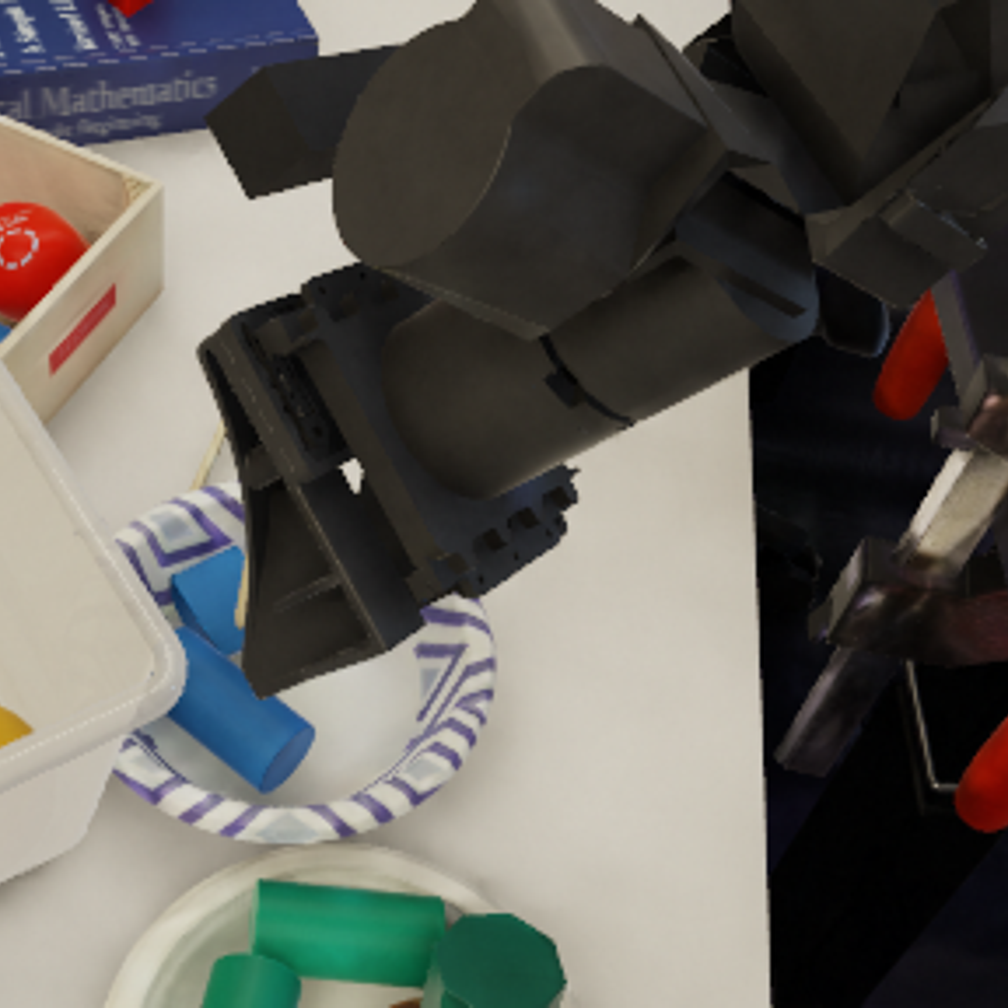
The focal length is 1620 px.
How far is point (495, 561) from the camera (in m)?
0.459
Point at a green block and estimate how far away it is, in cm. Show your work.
Pixel: (344, 950)
Edge pixels: (340, 982), (349, 886)
Apparent size = sqrt((349 - 340)^2 + (982 - 886)^2) = 96 px
Physical size: about 2.9 cm
Depth = focal length * physical size / apparent size = 1620 * 2.9 / 96 = 48.9 cm
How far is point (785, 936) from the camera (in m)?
0.900
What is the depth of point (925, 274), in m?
0.372
